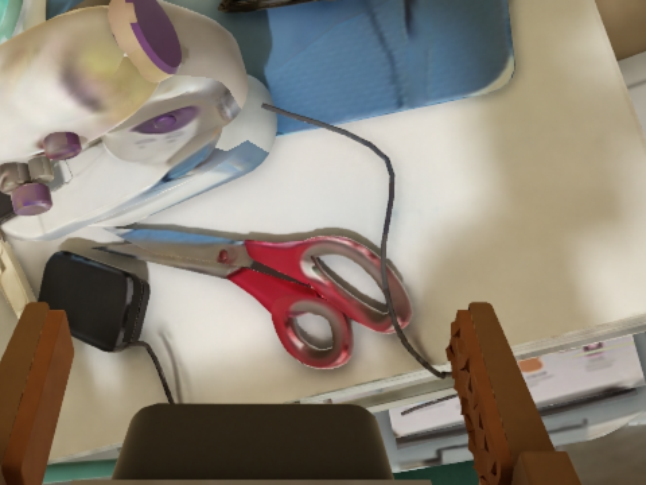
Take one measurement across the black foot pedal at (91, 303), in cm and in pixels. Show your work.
Real span ≈ 6.0 cm
Opposite edges: (79, 339), (105, 262)
Apparent span = √((105 - 79)² + (339 - 262)²) = 81 px
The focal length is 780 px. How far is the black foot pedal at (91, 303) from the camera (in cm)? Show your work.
Depth = focal length · real span / apparent span = 780 · 6.0 / 81 = 57.8 cm
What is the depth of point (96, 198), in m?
0.517
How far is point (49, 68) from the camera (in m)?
0.388
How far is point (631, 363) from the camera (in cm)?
85.5
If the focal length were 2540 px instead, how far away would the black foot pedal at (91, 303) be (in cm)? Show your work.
Depth = focal length · real span / apparent span = 2540 · 6.0 / 81 = 188.1 cm
